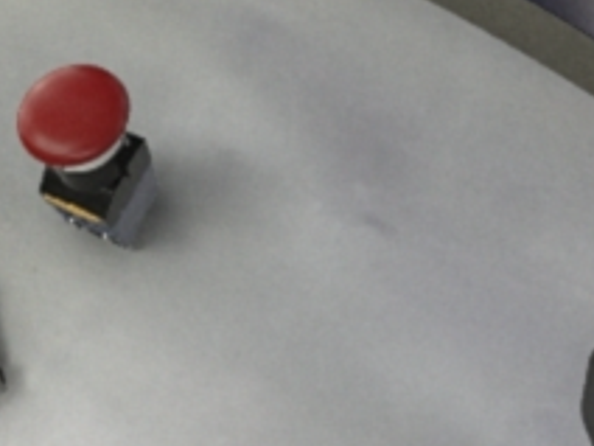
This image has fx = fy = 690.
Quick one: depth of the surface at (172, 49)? About 304 millimetres.
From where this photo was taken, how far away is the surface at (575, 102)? About 304 millimetres.
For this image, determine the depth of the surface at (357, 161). About 286 millimetres.
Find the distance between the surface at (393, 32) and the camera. About 313 millimetres.
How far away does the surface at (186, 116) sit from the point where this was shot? About 291 millimetres.
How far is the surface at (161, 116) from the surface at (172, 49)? About 36 millimetres.
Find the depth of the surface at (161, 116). About 290 millimetres.
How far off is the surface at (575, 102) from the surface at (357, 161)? About 113 millimetres.
